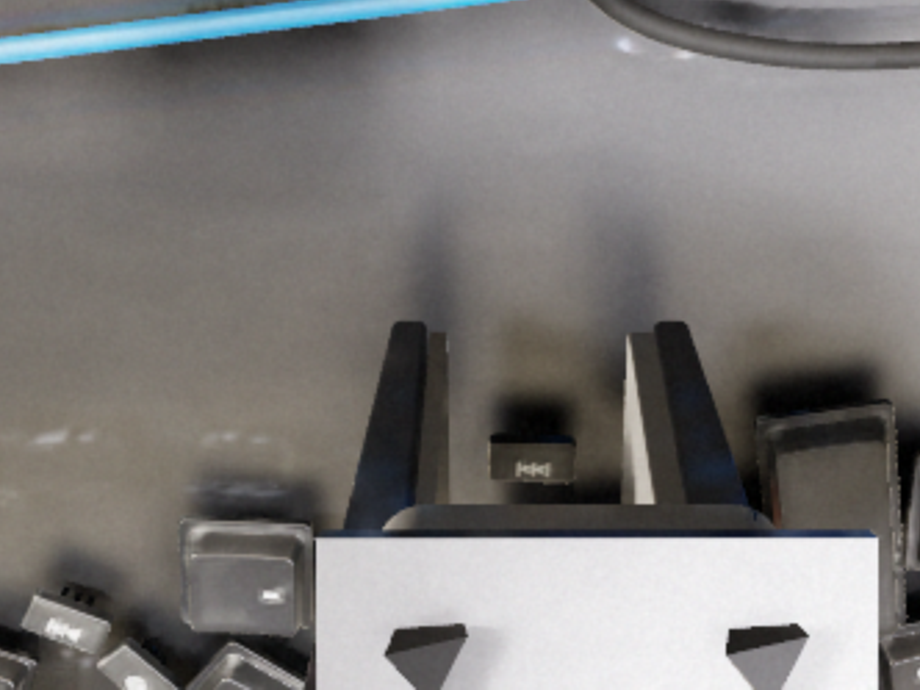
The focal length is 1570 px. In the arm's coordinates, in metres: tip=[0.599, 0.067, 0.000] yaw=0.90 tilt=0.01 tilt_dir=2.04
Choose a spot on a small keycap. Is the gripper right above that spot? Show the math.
Small keycap: at (505, 464)
Where the gripper would land: (535, 369)
Offset right in the picture ~ -0.004 m
Offset up in the picture ~ -0.011 m
Picture right, in the arm's axes = (cos(yaw), sin(yaw)) = (cos(0.90), sin(0.90)) = (0.622, 0.783)
Picture up, in the arm's axes = (-sin(yaw), cos(yaw)) = (-0.783, 0.622)
Move = offset right * picture right + offset up * picture up = -0.004 * (0.622, 0.783) + (-0.011) * (-0.783, 0.622) = (0.006, -0.010) m
New position = tip + move = (0.599, 0.067) + (0.006, -0.010) = (0.605, 0.057) m
Length of the move = sqrt(0.006**2 + (-0.010)**2) = 0.012 m
Lined up (within 0.02 m)? 0.012 < 0.02, so yes
